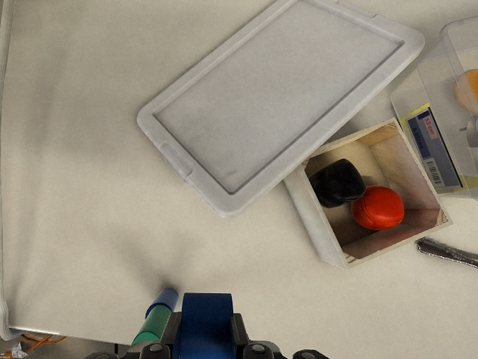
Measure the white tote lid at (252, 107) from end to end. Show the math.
Actual size: about 33.3 cm
Opposite edges: (177, 174), (366, 9)
Apparent size = sqrt((366 - 177)^2 + (174 - 9)^2) = 251 px
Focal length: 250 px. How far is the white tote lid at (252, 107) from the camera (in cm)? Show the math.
Depth = focal length * actual size / apparent size = 250 * 33.3 / 251 = 33.2 cm
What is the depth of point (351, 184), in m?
0.284
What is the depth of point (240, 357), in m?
0.108
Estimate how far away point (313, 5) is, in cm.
36.9
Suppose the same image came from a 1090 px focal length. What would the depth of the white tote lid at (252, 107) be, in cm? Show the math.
Depth = focal length * actual size / apparent size = 1090 * 33.3 / 251 = 144.6 cm
